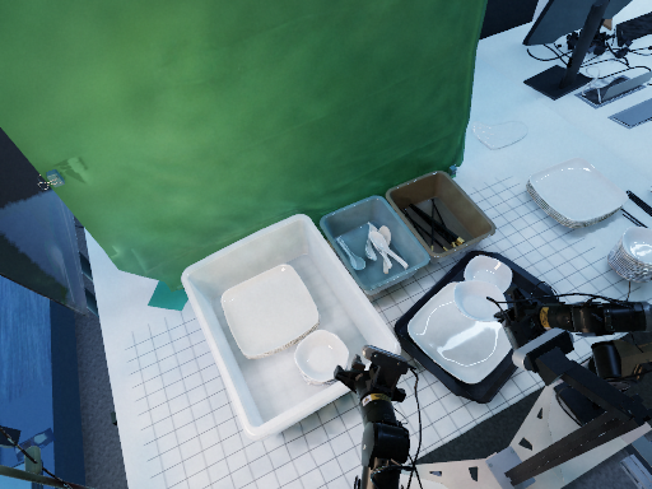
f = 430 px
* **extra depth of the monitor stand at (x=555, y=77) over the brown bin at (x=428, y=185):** 0.4 m
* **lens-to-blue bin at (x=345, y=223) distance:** 1.4 m
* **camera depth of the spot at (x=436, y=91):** 1.2 m
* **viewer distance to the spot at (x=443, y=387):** 1.1 m
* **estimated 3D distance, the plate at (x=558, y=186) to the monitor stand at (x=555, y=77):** 0.7 m
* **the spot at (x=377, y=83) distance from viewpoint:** 1.1 m
